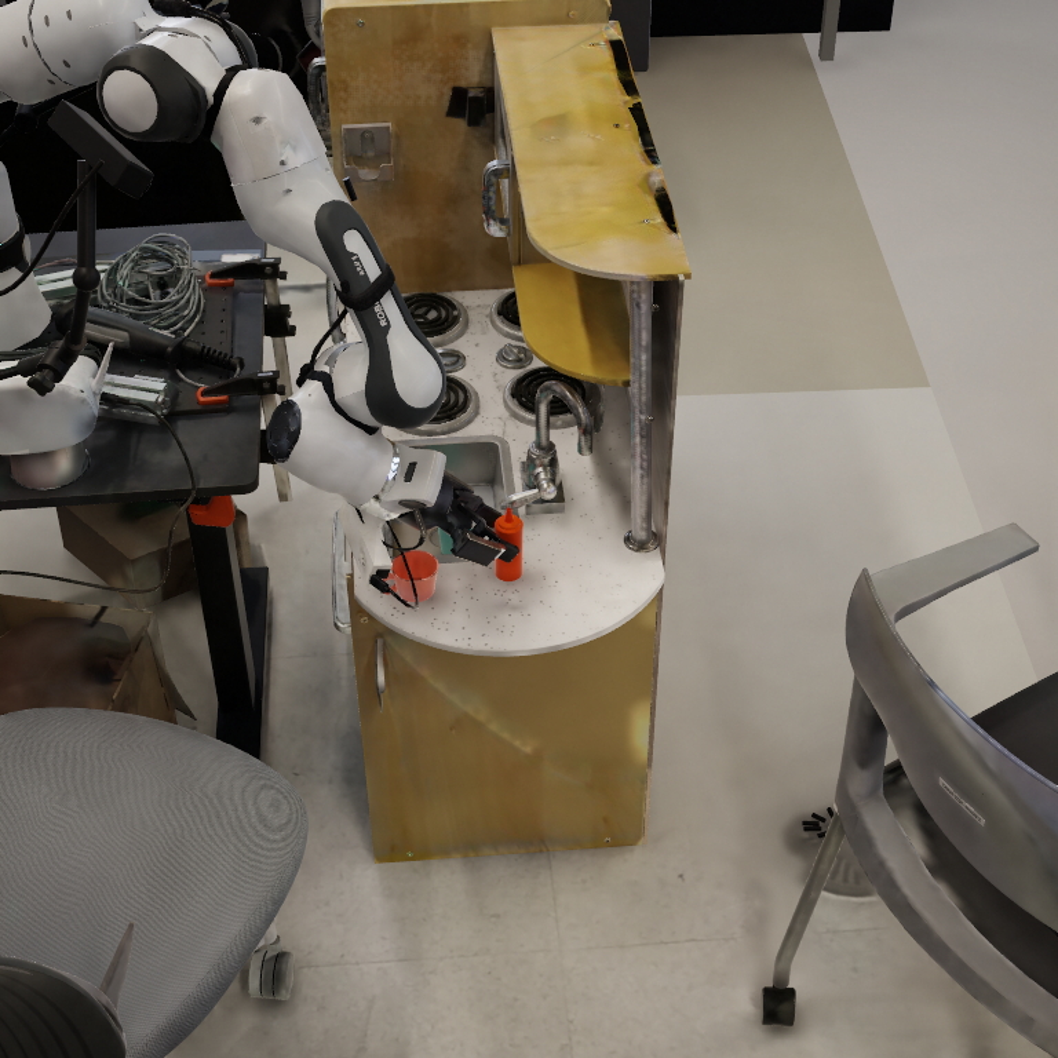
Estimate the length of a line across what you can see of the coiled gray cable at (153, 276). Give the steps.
Physical size ≈ 11.9 cm
Endpoints: (113, 262), (198, 293)
Apparent size = √((198 − 113)² + (293 − 262)²) = 90 px
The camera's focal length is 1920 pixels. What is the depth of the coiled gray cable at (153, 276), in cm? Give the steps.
Distance = focal length × physical size ÷ apparent size = 1920 × 11.9 ÷ 90 = 253.9 cm
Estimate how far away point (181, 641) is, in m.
3.09
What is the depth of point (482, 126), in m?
2.65
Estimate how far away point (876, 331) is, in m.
3.75
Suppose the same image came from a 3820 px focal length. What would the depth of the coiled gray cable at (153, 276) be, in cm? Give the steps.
Distance = focal length × physical size ÷ apparent size = 3820 × 11.9 ÷ 90 = 505.1 cm
